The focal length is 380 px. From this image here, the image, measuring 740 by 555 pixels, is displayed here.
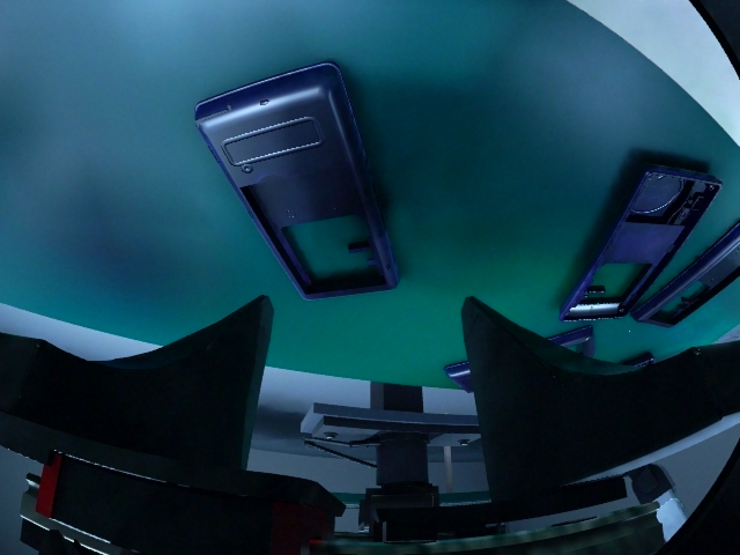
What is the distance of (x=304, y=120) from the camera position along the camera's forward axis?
119mm

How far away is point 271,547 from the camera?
2.7 centimetres

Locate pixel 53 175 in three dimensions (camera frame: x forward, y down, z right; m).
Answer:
(0.141, -0.051, -0.158)

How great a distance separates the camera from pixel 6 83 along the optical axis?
0.097 metres

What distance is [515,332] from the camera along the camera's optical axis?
0.104m

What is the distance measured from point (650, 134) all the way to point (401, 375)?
0.261 metres

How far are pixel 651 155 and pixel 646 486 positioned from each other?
0.604 meters

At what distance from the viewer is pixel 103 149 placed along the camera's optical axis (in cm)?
13.4

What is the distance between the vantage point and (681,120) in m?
0.116

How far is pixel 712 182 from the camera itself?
126 millimetres

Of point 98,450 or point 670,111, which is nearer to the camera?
point 98,450

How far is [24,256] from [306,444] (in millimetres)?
370

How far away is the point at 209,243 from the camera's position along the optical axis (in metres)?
0.186

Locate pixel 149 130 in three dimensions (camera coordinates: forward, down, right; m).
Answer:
(0.129, -0.059, -0.089)

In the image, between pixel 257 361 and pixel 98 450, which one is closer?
pixel 98 450

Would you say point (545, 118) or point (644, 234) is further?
point (644, 234)

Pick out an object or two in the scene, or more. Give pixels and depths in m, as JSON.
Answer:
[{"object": "black plastic housing", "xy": [726, 250], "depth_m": 0.167}]
